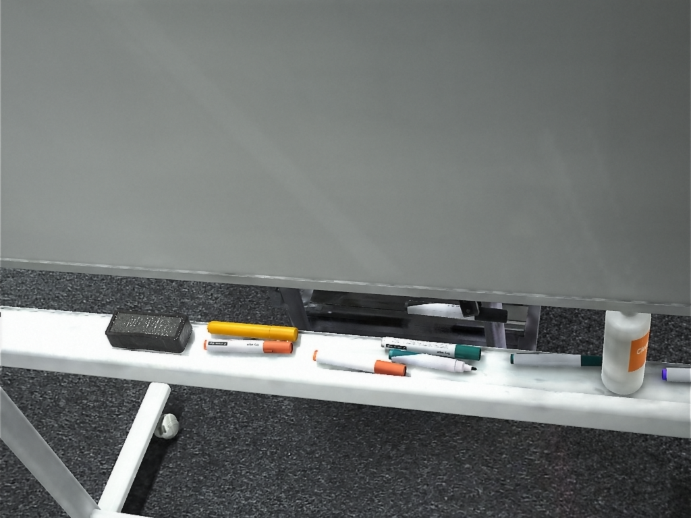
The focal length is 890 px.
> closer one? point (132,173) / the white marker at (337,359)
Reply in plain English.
Of the white marker at (337,359) and point (132,173), the one nearer the lens is point (132,173).
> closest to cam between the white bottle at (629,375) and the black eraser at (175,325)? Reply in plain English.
Comparing the white bottle at (629,375) with the black eraser at (175,325), the nearer to the camera is the white bottle.
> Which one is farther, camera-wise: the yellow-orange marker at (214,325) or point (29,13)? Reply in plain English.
Comparing how far the yellow-orange marker at (214,325) and point (29,13) are from the camera, the farther is the yellow-orange marker at (214,325).
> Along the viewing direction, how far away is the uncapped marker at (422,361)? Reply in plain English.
The uncapped marker at (422,361) is at a depth of 1239mm.
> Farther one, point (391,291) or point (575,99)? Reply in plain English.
Depth comparison of point (391,291) and point (575,99): the farther is point (391,291).
